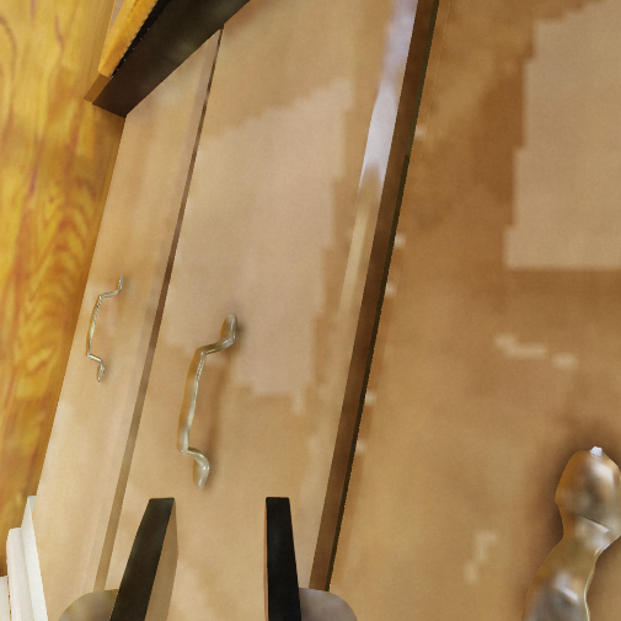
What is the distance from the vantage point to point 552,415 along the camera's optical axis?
0.447ft

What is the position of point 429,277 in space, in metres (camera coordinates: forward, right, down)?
(0.170, 0.048, -0.016)

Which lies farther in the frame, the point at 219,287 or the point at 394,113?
the point at 219,287

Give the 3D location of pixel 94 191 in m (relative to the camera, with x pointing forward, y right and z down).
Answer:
(0.694, -0.434, -0.241)

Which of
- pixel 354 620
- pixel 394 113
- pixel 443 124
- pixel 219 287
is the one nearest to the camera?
pixel 354 620

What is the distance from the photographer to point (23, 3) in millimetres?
563

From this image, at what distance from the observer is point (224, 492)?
9.78 inches

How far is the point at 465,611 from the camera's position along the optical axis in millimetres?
147

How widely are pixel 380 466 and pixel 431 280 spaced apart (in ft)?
0.26

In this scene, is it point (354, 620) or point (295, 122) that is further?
point (295, 122)

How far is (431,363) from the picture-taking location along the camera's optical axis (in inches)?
6.50

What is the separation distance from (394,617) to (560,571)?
8.1 cm

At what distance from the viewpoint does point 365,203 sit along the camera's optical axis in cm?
20.1

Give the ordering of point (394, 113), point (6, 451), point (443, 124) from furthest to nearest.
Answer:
point (6, 451) → point (394, 113) → point (443, 124)

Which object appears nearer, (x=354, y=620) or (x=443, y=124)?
(x=354, y=620)

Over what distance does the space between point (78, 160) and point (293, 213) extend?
65.7cm

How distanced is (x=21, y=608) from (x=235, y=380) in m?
0.63

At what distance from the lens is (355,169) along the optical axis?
204mm

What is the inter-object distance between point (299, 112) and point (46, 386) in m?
0.73

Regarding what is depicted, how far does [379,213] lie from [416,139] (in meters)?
0.04

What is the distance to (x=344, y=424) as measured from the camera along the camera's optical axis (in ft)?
0.67

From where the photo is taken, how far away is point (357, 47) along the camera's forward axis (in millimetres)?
215

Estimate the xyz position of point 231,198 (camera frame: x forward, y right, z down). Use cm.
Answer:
(29.2, -6.4, -9.1)
